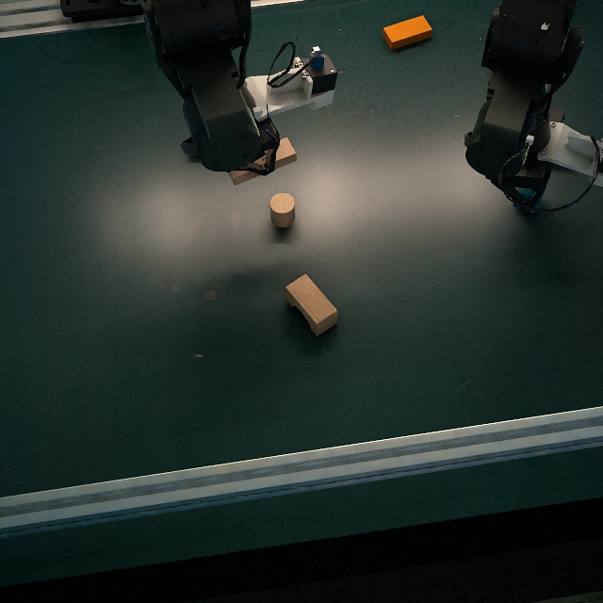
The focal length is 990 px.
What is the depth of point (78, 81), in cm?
127.9
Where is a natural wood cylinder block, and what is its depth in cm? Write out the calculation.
Position in the image: (286, 209)
Edge pixels: (281, 193), (283, 226)
Apparent size = sqrt((283 - 281)**2 + (226 - 193)**2) = 33 px
True size ~ 3.9 cm
Depth = focal length * true size / apparent size = 990 * 3.9 / 33 = 117.0 cm
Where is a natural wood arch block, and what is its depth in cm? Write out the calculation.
Position in the image: (306, 300)
Edge pixels: (292, 282), (330, 327)
Apparent size = sqrt((330 - 292)**2 + (327 - 282)**2) = 59 px
True size ~ 6.5 cm
Depth = focal length * true size / apparent size = 990 * 6.5 / 59 = 109.1 cm
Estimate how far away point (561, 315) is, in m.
1.100
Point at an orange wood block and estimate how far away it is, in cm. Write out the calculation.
Position in the image: (414, 35)
Edge pixels: (385, 39), (429, 25)
Apparent size = sqrt((429 - 385)**2 + (39 - 25)**2) = 46 px
True size ~ 6.1 cm
Depth = focal length * true size / apparent size = 990 * 6.1 / 46 = 131.3 cm
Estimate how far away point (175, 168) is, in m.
1.208
